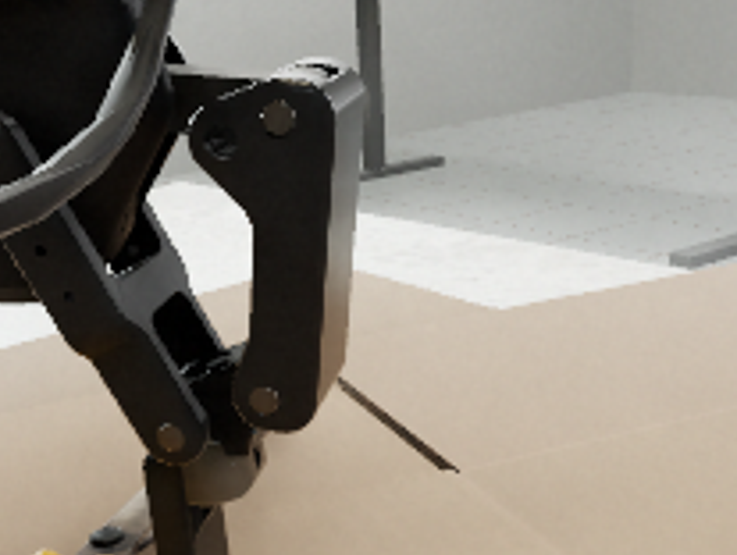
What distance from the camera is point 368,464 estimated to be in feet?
1.030

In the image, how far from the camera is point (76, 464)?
12.89 inches

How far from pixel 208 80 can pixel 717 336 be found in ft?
0.803

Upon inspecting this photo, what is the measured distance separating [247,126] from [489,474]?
144mm

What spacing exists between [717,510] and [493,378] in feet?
0.331

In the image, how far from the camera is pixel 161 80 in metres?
0.196

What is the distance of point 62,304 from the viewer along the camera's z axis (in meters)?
0.199

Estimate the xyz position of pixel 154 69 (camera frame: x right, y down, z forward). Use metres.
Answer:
(-0.032, -0.031, 0.181)

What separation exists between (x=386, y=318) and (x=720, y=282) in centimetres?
12.0

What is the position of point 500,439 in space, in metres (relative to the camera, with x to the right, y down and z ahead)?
(0.035, 0.044, 0.324)

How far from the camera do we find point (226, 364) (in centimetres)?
21.0

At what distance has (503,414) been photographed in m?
0.341

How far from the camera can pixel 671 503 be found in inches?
11.16

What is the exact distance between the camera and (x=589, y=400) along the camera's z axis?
34.8cm

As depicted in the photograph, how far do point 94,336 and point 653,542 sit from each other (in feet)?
0.444

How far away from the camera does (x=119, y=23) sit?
0.192 meters

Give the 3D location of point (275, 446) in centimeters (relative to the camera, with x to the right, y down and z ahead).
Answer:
(-2.6, 4.7, 32.9)
